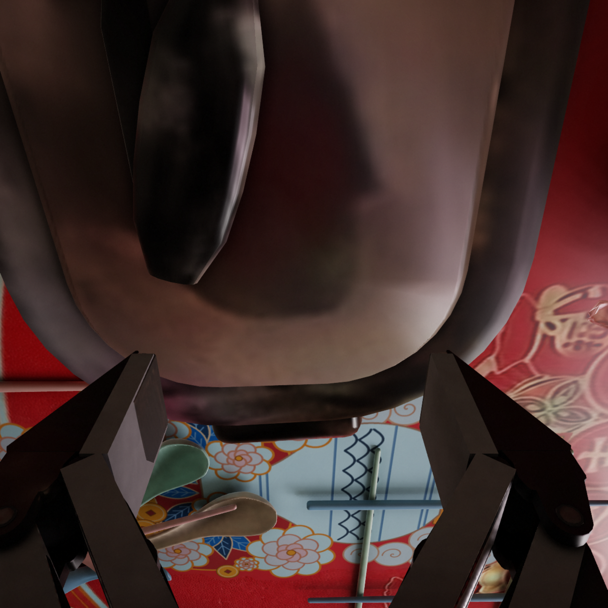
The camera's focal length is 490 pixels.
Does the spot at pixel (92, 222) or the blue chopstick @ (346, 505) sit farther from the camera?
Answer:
blue chopstick @ (346, 505)
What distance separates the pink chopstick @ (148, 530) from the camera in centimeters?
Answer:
34.8
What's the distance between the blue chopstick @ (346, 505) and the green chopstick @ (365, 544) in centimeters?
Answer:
5.8
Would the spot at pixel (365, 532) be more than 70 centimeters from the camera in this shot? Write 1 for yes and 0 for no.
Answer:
0
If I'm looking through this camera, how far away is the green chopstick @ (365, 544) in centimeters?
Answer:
38.3
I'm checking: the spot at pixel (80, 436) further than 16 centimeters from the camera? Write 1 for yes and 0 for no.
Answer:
0
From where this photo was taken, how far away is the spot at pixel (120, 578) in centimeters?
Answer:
7.9
